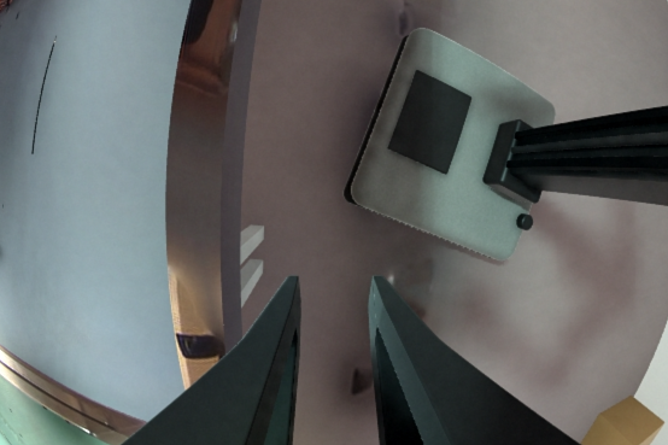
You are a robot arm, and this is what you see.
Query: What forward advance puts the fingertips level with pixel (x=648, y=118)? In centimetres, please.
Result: 16.6 centimetres.
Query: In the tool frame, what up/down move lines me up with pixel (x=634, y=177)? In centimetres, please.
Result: The gripper should go 2.4 centimetres down.
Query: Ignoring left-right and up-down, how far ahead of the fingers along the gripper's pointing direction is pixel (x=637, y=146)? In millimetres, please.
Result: It's 172 millimetres.
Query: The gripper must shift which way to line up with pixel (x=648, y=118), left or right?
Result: From what I can see, right.
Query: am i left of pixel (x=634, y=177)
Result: Yes.
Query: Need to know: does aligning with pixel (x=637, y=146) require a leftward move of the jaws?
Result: No.
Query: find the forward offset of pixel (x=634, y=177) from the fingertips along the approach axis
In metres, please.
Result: Roughly 0.152 metres ahead of the tips.
